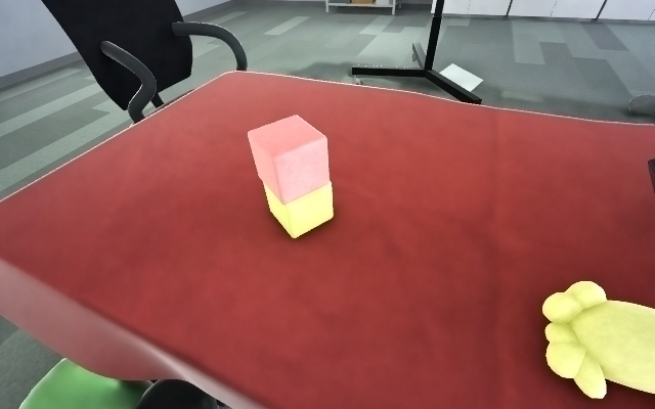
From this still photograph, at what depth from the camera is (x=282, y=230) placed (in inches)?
14.14

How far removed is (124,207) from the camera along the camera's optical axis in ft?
1.326

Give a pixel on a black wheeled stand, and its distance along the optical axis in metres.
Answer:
[472,99], 1.890 metres

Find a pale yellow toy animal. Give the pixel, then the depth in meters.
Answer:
(592, 330), 0.218 meters

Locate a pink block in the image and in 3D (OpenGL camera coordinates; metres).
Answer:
(303, 166), at (-0.024, 0.038, -0.287)

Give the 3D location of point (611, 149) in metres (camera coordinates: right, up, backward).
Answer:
(0.433, 0.083, -0.445)

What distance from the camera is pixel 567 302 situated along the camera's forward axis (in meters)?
0.230

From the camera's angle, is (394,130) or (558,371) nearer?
(558,371)

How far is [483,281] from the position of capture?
0.973 ft

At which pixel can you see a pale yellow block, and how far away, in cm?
(319, 212), 34.7 cm

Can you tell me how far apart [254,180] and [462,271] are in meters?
0.299

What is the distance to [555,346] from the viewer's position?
0.738 ft

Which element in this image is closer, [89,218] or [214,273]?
[214,273]

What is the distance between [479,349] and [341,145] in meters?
0.343

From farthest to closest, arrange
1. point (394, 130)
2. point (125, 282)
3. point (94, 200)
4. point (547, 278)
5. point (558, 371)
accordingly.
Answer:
1. point (394, 130)
2. point (94, 200)
3. point (125, 282)
4. point (547, 278)
5. point (558, 371)

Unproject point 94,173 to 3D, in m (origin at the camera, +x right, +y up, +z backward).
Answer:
(-0.371, 0.050, -0.465)

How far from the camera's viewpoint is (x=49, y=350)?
1.020m

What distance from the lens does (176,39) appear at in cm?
124.4

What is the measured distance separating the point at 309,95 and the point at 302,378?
550mm

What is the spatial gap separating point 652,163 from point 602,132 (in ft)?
1.294

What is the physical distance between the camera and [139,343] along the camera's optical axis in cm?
28.8
